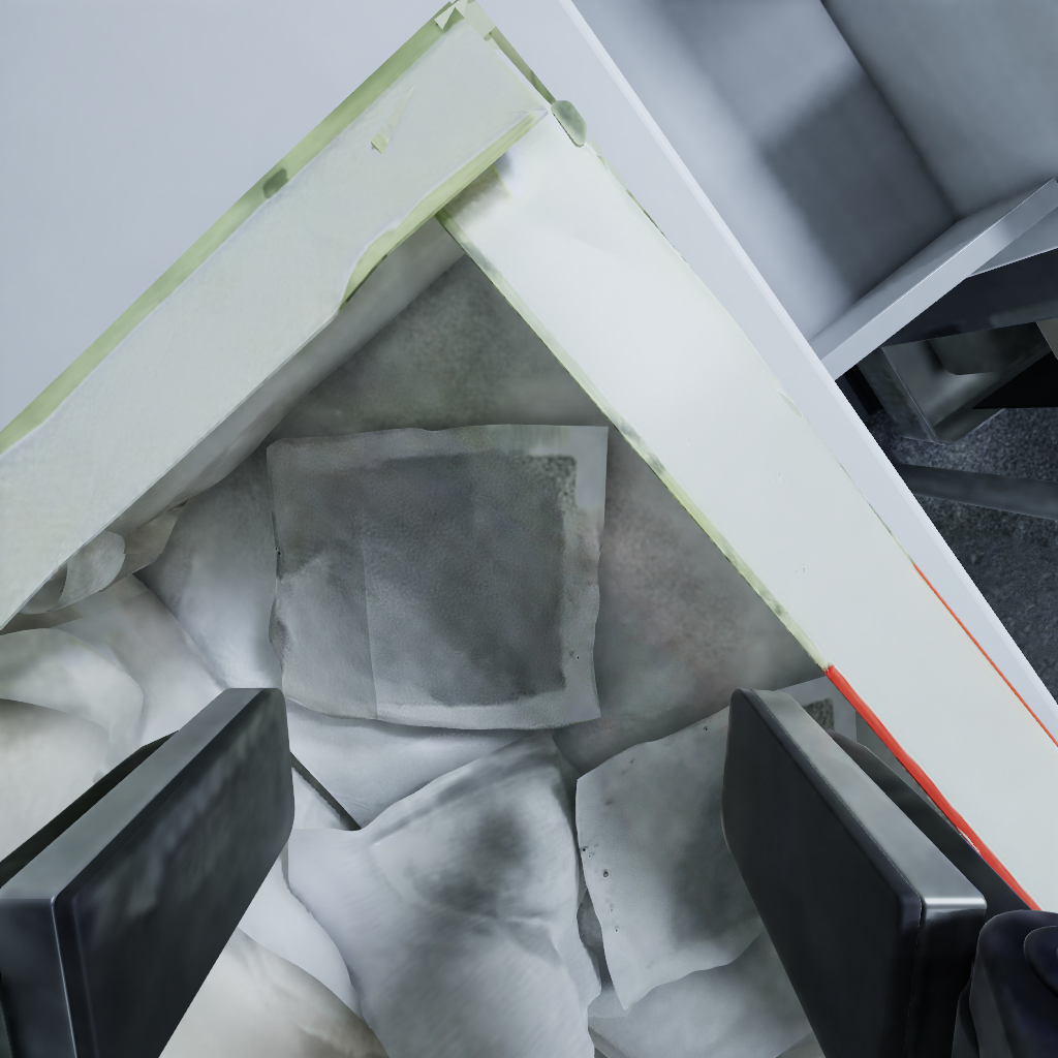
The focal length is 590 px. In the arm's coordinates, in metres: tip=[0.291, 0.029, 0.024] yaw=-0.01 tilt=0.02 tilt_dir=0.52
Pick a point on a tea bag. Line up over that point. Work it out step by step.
Tea bag: at (452, 607)
Spot straight below the gripper: (508, 638)
Error right in the picture ~ -0.012 m
Error up in the picture ~ 0.007 m
Picture right, in the arm's axes = (cos(yaw), sin(yaw)) = (cos(-0.01), sin(-0.01)) = (1.000, -0.010)
Picture up, in the arm's axes = (-sin(yaw), cos(yaw)) = (0.010, 1.000)
Move = error right * picture right + error up * picture up = -0.012 * (1.000, -0.010) + 0.007 * (0.010, 1.000) = (-0.012, 0.007) m
Target = tip + move = (0.291, 0.029) + (-0.012, 0.007) = (0.279, 0.036) m
Length of the move = sqrt((-0.012)**2 + 0.007**2) = 0.014 m
Lined up to begin with (within 0.02 m)? 0.014 < 0.02, so yes
